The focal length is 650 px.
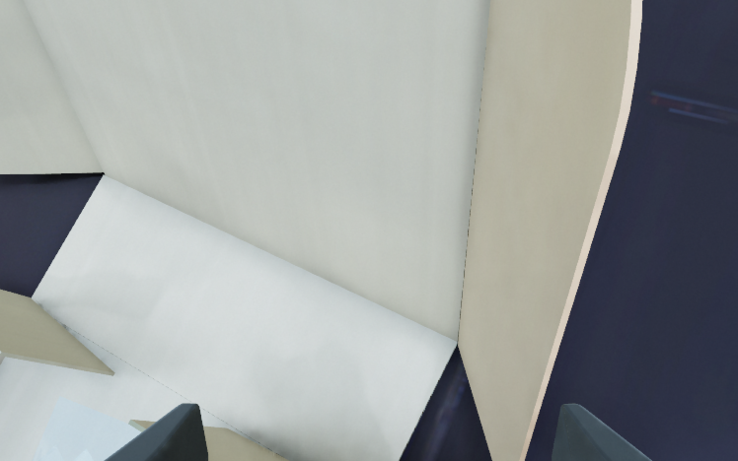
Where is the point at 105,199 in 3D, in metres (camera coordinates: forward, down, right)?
(0.334, -0.015, -0.133)

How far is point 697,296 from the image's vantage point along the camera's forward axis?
0.24 meters

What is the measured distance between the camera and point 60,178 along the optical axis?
13.79 inches

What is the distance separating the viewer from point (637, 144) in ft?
0.86

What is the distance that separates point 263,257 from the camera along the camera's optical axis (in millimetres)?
296

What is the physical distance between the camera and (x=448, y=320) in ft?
0.82

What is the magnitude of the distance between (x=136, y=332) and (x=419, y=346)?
135mm

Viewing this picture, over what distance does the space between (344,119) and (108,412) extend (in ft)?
0.60

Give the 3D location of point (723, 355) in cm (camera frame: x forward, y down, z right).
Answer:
(22.7, 4.5, 12.9)

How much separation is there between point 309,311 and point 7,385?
0.516 ft

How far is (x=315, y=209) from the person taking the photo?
0.827 feet

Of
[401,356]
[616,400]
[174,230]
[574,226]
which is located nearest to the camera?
[574,226]

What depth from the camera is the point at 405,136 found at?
199mm

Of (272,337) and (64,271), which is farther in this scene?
(64,271)

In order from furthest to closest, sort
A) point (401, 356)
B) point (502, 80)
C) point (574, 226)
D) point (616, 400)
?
point (401, 356) → point (616, 400) → point (502, 80) → point (574, 226)

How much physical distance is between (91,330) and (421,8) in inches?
9.03

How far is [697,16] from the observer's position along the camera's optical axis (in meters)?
0.27

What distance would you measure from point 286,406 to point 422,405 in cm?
5.9

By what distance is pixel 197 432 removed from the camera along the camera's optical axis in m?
0.11

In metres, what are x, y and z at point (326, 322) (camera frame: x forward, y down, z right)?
(0.276, 0.040, -0.018)

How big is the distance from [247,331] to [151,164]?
8.9 centimetres

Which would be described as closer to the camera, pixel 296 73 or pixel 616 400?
pixel 296 73

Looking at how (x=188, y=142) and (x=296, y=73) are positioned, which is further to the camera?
(x=188, y=142)
